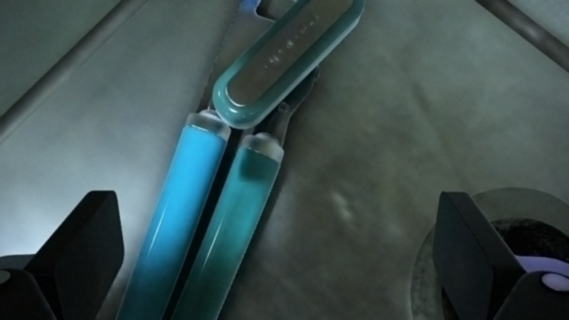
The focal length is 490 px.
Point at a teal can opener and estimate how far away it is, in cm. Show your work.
Location: (270, 58)
Opposite edges: (182, 132), (276, 176)
Apparent size = sqrt((276 - 182)**2 + (176 - 132)**2) = 104 px
Physical size ~ 5.0 cm
Depth = focal length * physical size / apparent size = 490 * 5.0 / 104 = 23.6 cm
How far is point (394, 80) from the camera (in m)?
0.271
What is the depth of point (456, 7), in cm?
27.6
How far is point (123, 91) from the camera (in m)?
0.263
